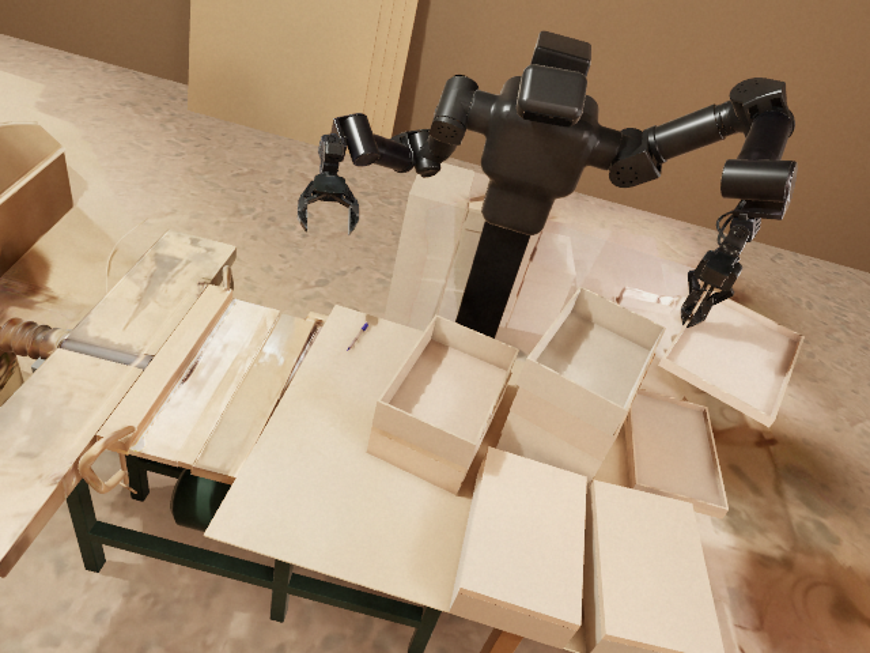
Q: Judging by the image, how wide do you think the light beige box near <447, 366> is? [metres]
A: 0.25 metres
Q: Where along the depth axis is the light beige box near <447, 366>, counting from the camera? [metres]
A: 1.64 metres
